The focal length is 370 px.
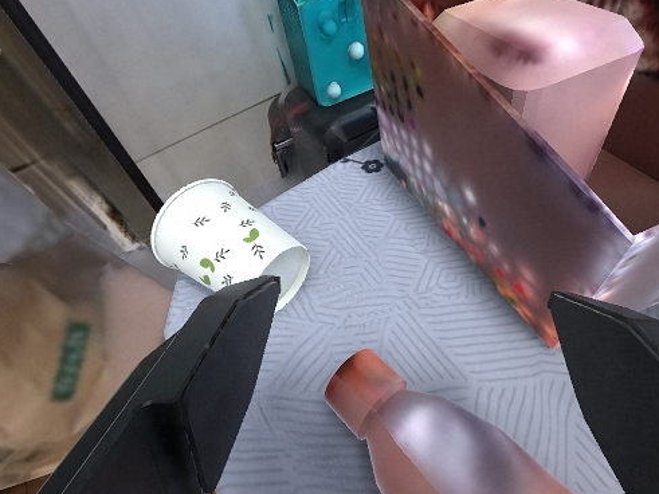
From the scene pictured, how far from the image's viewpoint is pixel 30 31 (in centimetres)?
43.0

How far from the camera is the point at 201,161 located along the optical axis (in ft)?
2.846

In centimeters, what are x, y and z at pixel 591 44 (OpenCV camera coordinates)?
(12.6, -9.7, 16.4)

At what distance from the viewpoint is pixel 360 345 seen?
0.230 m

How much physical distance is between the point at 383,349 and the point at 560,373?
10.0 cm

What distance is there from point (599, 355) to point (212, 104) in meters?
0.847

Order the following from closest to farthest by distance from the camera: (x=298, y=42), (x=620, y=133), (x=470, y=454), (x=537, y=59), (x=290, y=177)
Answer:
(x=470, y=454)
(x=537, y=59)
(x=620, y=133)
(x=298, y=42)
(x=290, y=177)

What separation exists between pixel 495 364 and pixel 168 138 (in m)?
0.788

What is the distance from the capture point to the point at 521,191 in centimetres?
16.7

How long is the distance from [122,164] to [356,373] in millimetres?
534

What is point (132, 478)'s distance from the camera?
5.8 cm

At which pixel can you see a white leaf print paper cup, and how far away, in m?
(197, 236), 0.233 m

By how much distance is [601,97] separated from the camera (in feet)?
0.593

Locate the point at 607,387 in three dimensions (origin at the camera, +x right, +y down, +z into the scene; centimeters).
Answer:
(5.9, 3.0, 7.3)

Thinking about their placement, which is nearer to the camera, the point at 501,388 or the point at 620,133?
the point at 501,388

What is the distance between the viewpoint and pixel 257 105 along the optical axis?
2.780 ft

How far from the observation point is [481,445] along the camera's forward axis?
0.447 ft

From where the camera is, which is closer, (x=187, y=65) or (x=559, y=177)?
(x=559, y=177)
